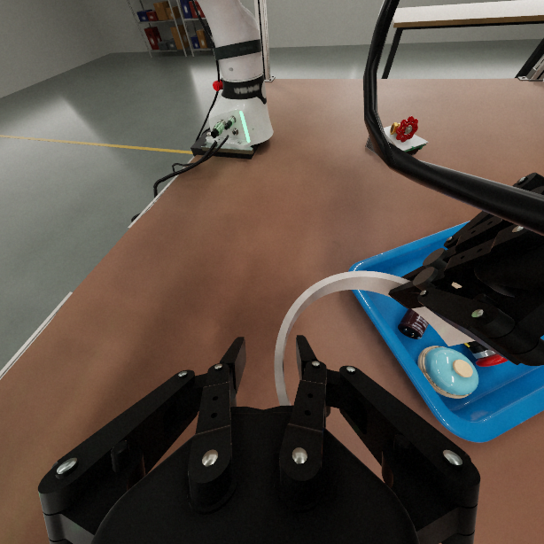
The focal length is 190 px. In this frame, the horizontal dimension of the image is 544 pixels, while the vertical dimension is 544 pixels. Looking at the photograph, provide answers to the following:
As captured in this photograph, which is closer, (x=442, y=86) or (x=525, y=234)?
(x=525, y=234)

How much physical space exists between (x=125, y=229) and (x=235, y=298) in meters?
1.772

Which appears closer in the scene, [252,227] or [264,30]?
[252,227]

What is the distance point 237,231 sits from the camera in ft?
1.474

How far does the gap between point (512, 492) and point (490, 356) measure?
0.145 m

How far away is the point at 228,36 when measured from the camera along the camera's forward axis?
429 mm

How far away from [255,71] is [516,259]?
0.657m

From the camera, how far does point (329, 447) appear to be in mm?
62

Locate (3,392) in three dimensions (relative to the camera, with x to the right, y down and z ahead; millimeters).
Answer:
(-433, 196, 303)

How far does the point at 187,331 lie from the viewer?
33.0 centimetres

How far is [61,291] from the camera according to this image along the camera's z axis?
133.2cm

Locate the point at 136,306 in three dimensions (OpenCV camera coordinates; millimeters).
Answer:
(-263, 70, 365)

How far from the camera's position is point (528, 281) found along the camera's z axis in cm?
7.4

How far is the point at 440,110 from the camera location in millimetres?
692

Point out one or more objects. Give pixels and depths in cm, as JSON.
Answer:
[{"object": "light blue bell", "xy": [444, 375], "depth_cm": 23.5}, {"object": "white semicircular bracket", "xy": [343, 280], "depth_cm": 17.5}]

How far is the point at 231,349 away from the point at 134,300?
34.2cm

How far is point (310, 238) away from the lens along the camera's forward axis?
41.9 centimetres

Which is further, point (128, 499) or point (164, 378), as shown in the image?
point (164, 378)
